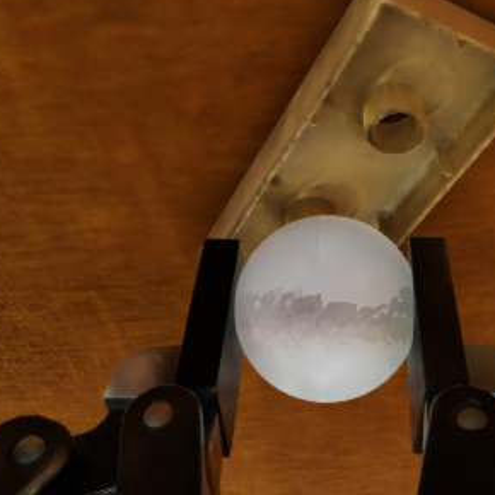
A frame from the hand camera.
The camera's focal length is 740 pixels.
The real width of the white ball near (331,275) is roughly 32 millimetres.
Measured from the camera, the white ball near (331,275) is 127 millimetres away.
